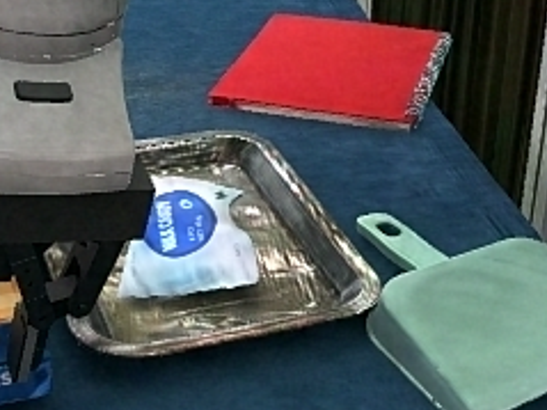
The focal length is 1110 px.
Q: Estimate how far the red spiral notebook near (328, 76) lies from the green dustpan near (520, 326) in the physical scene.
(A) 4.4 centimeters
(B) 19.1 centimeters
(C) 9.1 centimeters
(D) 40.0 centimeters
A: D
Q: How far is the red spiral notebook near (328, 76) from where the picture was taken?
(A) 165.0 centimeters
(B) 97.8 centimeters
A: B
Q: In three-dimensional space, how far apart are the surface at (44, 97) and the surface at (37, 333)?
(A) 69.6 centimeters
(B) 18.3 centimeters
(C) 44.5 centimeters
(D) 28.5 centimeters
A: B
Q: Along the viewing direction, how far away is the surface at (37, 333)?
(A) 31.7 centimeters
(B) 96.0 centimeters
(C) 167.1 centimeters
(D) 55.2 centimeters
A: D
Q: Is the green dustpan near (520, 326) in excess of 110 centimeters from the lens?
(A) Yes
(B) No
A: B
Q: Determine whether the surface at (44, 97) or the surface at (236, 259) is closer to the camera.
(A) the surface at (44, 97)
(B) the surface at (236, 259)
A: A
